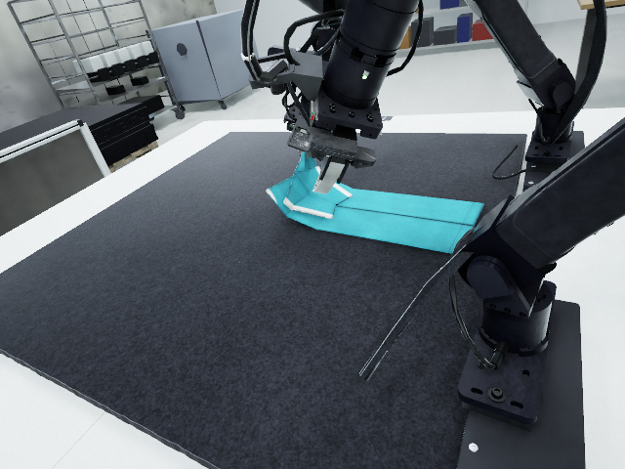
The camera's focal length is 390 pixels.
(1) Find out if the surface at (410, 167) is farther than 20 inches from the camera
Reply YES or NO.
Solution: YES
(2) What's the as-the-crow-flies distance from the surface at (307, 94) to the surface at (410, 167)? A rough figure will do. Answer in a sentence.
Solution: The 3D distance between the surface at (307, 94) and the surface at (410, 167) comes to 24 inches.
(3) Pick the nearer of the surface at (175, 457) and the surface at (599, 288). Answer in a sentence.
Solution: The nearer to the camera, of the surface at (175, 457) and the surface at (599, 288), is the surface at (175, 457).
